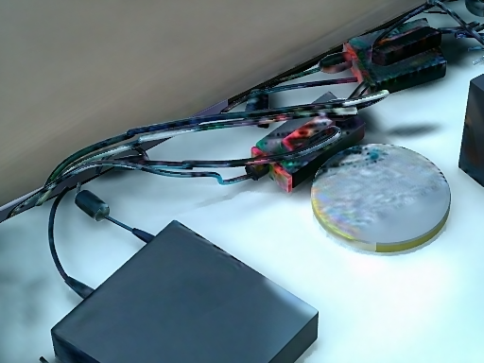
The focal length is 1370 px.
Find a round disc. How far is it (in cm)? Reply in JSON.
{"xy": [386, 183], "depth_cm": 112.6}
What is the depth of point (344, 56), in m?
1.231
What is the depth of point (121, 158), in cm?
115.4
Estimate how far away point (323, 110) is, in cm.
113.2
